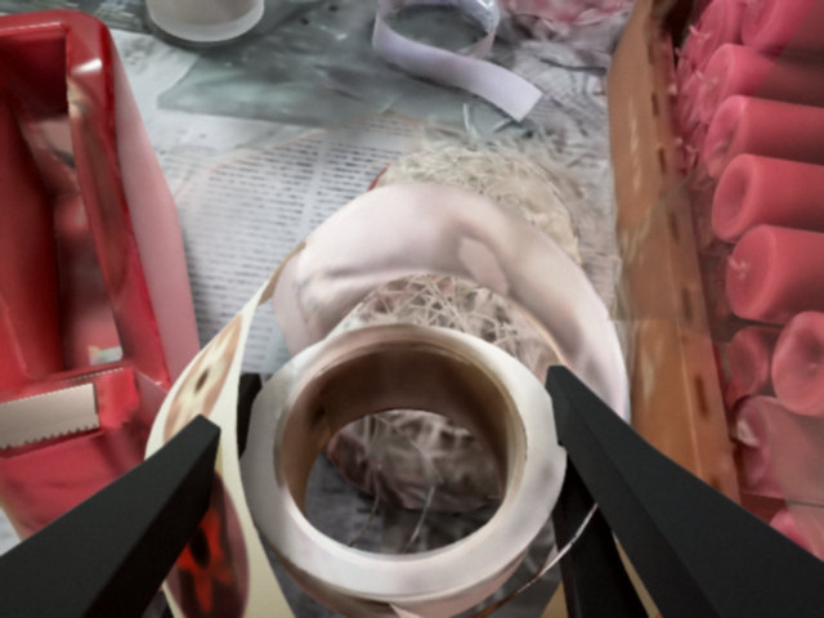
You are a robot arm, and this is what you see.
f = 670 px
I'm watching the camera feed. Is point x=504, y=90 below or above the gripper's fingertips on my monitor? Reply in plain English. In the image, point x=504, y=90 is above the gripper's fingertips.
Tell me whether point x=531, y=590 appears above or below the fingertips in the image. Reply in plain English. In the image, point x=531, y=590 is below the fingertips.
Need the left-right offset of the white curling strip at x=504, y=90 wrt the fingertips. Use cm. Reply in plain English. Relative to the jaws, the side-to-side position of the white curling strip at x=504, y=90 is 5.6 cm right.
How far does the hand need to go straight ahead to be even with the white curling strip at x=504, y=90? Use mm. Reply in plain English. Projected onto the approach axis, the distance from the fingertips to the white curling strip at x=504, y=90 comes to 300 mm.
